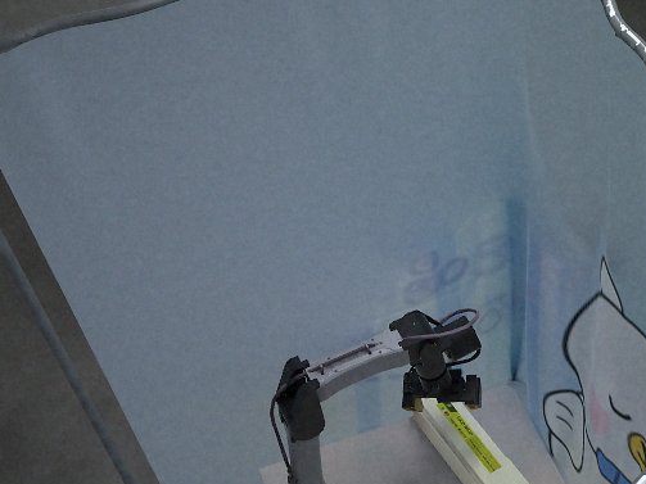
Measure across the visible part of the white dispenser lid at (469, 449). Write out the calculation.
True size ≈ 7.9 cm
Opposite edges: (457, 459), (487, 436)
Size in pixels = √((487 − 457)² + (459 − 436)²) = 38 px
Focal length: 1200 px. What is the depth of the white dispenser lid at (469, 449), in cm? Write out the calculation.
Distance = focal length × true size ÷ size in pixels = 1200 × 7.9 ÷ 38 = 249.5 cm
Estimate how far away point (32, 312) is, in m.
2.129
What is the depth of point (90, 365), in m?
3.758
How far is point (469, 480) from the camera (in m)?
2.404
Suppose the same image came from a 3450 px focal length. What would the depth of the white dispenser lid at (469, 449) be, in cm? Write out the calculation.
Distance = focal length × true size ÷ size in pixels = 3450 × 7.9 ÷ 38 = 717.2 cm
